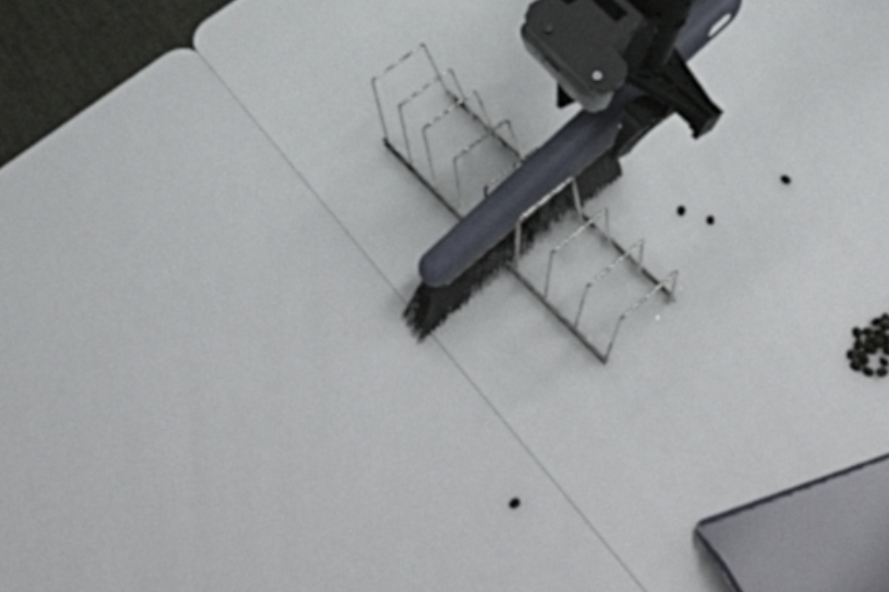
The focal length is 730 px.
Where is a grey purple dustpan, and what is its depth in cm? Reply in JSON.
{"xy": [884, 563], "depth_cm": 53.7}
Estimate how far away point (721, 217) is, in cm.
65.7
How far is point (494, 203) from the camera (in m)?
0.567
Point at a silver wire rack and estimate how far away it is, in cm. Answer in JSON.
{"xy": [580, 336], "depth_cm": 61.3}
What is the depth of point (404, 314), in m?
0.643
